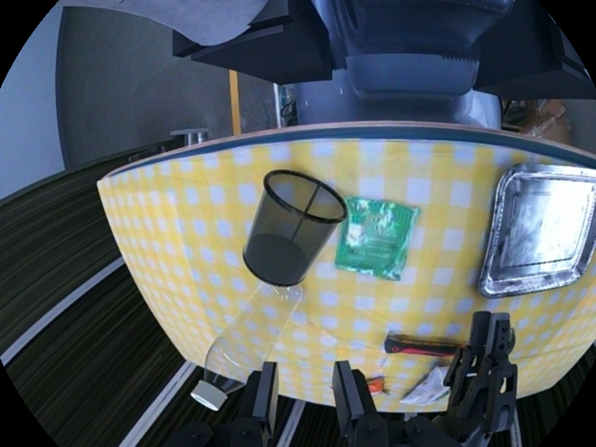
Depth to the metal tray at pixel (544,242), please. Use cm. 17.4 centimeters.
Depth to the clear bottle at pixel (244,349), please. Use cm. 19.3 centimeters.
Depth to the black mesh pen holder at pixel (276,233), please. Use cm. 19.8 centimeters.
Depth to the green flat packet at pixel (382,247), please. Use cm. 25.6 centimeters.
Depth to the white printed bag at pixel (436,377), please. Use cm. 30.2 centimeters.
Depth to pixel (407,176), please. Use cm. 21.9 centimeters.
